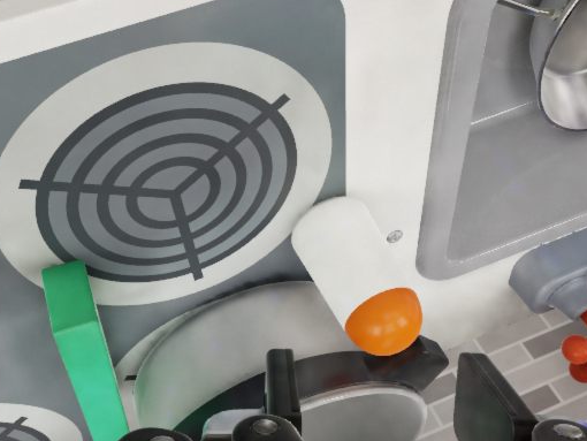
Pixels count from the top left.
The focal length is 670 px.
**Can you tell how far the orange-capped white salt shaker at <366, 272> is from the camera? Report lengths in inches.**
9.4 inches.

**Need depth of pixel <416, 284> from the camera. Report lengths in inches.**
Maybe 13.4 inches.

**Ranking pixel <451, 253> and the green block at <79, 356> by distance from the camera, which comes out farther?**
The farther one is pixel <451, 253>.

